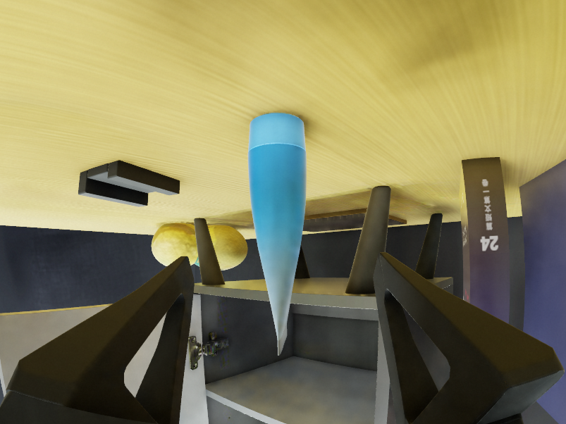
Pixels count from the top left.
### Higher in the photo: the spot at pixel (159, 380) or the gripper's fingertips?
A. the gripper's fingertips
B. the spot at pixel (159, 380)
A

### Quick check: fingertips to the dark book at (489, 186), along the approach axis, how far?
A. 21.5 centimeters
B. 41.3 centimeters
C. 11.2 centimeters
C

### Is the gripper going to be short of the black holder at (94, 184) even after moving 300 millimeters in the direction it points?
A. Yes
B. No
B

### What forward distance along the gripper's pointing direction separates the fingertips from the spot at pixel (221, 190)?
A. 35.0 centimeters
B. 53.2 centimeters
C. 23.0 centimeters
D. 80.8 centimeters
C

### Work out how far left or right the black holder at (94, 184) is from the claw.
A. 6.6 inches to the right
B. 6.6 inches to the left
B

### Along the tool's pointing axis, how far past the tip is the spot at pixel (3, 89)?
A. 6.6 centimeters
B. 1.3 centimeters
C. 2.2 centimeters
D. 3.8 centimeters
D

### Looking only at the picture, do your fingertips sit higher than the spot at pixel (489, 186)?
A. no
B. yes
A

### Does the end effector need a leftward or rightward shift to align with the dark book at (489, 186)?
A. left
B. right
B

